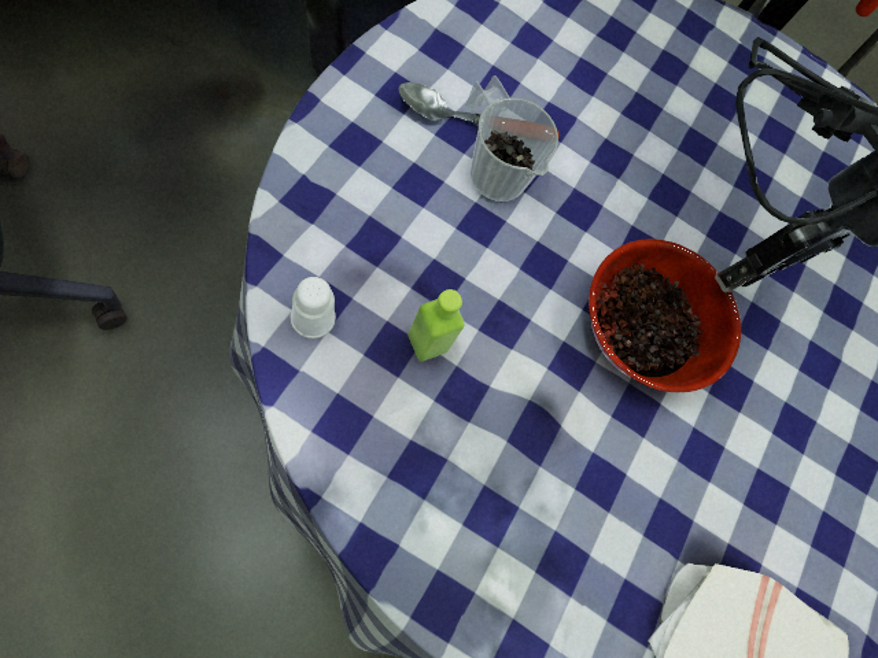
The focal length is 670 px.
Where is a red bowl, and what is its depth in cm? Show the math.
Position in the image: (677, 258)
Edges: (592, 280), (737, 352)
Apparent size = sqrt((737 - 592)^2 + (352 - 280)^2) = 162 px
Real size: about 16.4 cm
Distance from the camera = focal length * real size / apparent size = 670 * 16.4 / 162 = 67.8 cm
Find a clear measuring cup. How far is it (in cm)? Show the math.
Position in the image: (491, 176)
Edges: (509, 97), (517, 197)
Apparent size = sqrt((517 - 509)^2 + (197 - 97)^2) = 100 px
Real size: about 10.4 cm
Distance from the camera = focal length * real size / apparent size = 670 * 10.4 / 100 = 69.7 cm
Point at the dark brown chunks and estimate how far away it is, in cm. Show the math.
Position in the image: (615, 326)
Edges: (617, 271), (678, 369)
Apparent size = sqrt((678 - 617)^2 + (369 - 271)^2) = 115 px
Real size: about 12.2 cm
Distance from the camera = focal length * real size / apparent size = 670 * 12.2 / 115 = 71.1 cm
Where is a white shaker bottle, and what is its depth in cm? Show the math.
Position in the image: (310, 292)
Edges: (292, 307), (334, 307)
Apparent size = 334 - 292 = 42 px
Real size: about 3.8 cm
Distance from the camera = focal length * real size / apparent size = 670 * 3.8 / 42 = 60.6 cm
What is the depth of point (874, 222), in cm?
57.3
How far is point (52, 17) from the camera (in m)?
1.545
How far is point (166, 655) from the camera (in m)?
1.178
